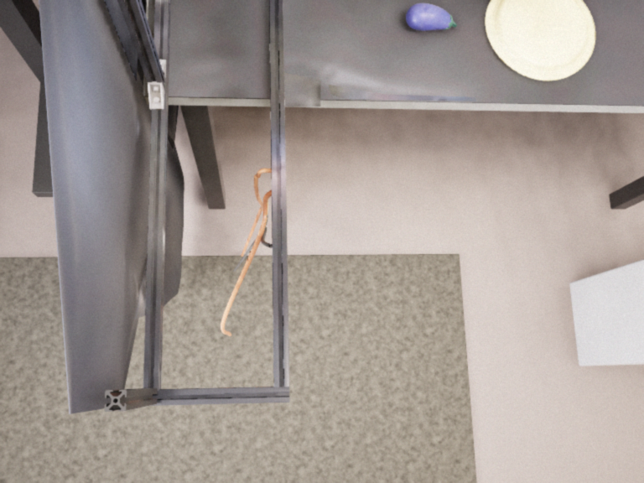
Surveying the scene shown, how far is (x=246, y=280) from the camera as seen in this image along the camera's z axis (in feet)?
5.19

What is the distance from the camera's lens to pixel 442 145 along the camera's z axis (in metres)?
1.73

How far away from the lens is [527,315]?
5.395ft

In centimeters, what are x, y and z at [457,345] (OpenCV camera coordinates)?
(34.6, 26.7, 160.1)

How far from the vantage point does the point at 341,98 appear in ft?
3.02

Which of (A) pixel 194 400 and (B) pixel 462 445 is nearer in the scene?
(A) pixel 194 400

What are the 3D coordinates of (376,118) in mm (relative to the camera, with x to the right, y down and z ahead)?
(149, -338, 1723)

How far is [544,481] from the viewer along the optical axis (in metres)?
1.56

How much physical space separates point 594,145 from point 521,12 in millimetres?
938

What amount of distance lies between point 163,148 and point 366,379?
0.91 meters

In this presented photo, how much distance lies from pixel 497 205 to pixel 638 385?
0.59 m

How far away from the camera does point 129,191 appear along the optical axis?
87.1 cm

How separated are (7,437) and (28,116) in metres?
0.80

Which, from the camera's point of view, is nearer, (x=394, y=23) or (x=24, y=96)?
(x=394, y=23)

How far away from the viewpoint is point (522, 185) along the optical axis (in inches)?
67.89

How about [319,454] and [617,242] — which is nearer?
[319,454]

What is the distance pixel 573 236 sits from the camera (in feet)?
5.60

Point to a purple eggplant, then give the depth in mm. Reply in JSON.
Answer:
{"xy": [428, 12], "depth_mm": 922}
